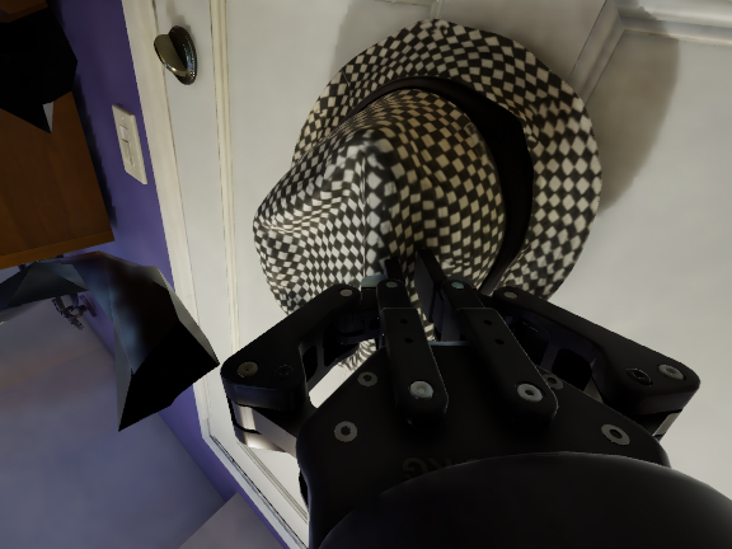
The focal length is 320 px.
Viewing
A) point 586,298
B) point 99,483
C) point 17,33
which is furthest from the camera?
point 99,483

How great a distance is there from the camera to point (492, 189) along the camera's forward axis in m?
0.181

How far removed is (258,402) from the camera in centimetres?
8.3

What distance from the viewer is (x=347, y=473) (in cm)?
6.4

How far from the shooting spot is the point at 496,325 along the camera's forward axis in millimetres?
100

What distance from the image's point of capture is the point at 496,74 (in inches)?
7.50

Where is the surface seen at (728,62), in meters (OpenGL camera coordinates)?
(0.180, 0.105, -0.170)

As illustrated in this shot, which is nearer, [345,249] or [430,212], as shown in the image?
[430,212]

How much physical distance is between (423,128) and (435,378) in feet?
0.416

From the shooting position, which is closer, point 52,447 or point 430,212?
point 430,212

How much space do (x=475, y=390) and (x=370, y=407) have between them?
2.8 cm

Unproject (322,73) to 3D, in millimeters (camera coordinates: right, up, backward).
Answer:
(-43, 195, -308)

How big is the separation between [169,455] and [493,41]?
1731 millimetres

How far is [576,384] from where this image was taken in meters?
0.113

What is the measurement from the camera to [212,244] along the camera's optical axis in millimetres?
543

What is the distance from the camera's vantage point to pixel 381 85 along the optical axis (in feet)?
0.734

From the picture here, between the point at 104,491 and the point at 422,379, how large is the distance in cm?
171.7

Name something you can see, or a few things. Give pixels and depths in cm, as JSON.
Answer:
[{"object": "light switch", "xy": [125, 117], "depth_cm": 55.0}]
